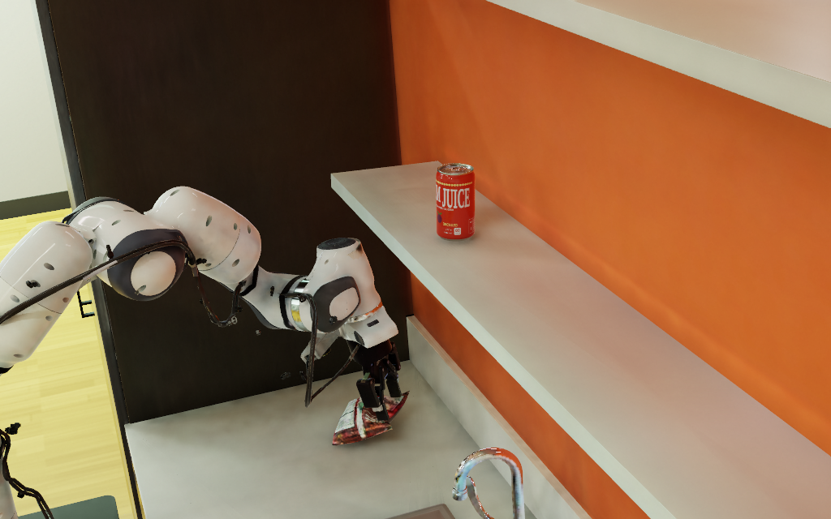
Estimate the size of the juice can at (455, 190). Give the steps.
True size ≈ 11.6 cm
Edge pixels: (455, 163), (455, 241)
Apparent size = 241 - 163 = 78 px
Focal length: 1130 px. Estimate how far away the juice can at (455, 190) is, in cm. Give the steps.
Distance from the camera = focal length · true size / apparent size = 1130 · 11.6 / 78 = 168.1 cm
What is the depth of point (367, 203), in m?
1.818
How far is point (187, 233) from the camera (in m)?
1.661
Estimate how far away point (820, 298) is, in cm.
106.2
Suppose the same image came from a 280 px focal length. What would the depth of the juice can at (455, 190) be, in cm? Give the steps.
Distance from the camera = focal length · true size / apparent size = 280 · 11.6 / 78 = 41.6 cm
